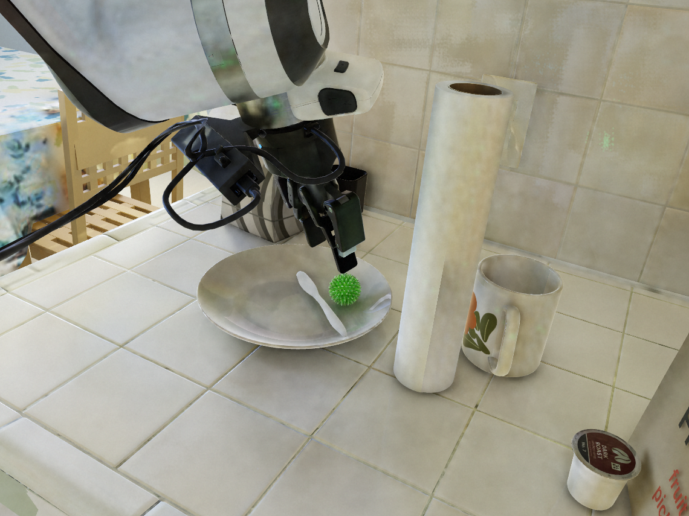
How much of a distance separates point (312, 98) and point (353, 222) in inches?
4.83

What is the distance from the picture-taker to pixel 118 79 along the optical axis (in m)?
0.36

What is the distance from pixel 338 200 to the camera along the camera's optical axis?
1.703 feet

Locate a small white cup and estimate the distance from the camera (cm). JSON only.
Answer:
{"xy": [591, 486], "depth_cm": 43.3}

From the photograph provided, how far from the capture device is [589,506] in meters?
0.44

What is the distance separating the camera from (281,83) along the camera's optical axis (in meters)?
0.38

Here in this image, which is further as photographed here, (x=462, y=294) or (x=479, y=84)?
(x=462, y=294)

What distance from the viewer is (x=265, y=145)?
514 mm

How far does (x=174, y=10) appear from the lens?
0.35 meters

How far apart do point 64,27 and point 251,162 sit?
15.9 cm

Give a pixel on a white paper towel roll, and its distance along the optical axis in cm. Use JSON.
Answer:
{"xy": [454, 249], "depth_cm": 47.5}

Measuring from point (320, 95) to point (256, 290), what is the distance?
11.06 inches

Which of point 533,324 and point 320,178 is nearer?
point 320,178

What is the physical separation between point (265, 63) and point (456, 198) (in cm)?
18.2

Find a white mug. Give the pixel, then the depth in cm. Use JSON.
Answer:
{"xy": [517, 283], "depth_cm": 61.2}

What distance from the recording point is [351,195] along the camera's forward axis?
20.51 inches

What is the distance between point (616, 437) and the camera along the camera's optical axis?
454 mm

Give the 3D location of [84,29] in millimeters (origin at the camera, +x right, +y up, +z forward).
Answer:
(-153, 134, 338)

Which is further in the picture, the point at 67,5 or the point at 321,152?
the point at 321,152

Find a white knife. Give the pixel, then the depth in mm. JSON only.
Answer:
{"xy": [338, 323], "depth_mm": 599}

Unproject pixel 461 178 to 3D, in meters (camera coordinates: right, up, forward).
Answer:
(0.091, 0.062, 0.446)
